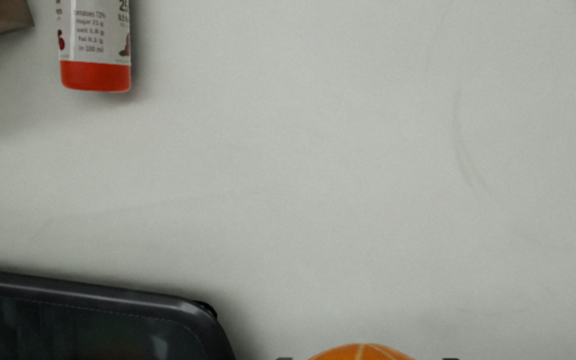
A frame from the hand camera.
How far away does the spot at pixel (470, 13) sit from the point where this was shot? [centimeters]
22.6 centimeters

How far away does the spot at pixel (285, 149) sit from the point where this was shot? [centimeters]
26.6 centimeters

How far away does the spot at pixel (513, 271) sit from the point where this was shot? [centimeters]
24.3 centimeters

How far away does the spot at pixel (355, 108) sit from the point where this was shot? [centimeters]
25.1 centimeters

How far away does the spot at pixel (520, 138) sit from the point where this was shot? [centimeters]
23.0 centimeters

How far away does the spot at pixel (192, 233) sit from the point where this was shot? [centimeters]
29.2 centimeters

